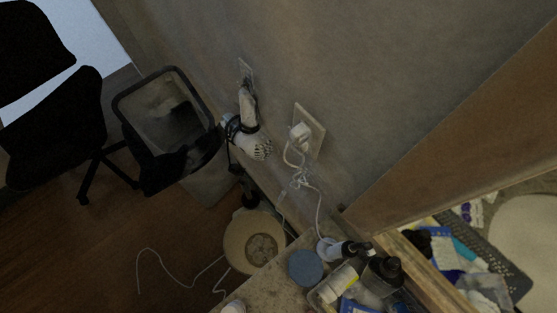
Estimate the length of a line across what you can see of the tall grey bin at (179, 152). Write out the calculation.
Actual size ≈ 62.7 cm
Opposite edges: (152, 73), (196, 200)
Size in the image = √((196 - 152)² + (200 - 73)²) = 134 px
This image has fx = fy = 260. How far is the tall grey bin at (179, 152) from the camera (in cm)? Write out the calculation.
Distance = focal length × actual size / size in the image = 260 × 62.7 / 134 = 121.7 cm
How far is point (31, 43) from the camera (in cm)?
104.3
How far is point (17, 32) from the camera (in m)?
0.996
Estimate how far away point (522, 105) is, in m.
0.148
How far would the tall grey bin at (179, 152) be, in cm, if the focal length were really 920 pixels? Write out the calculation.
Distance = focal length × actual size / size in the image = 920 × 62.7 / 134 = 430.5 cm
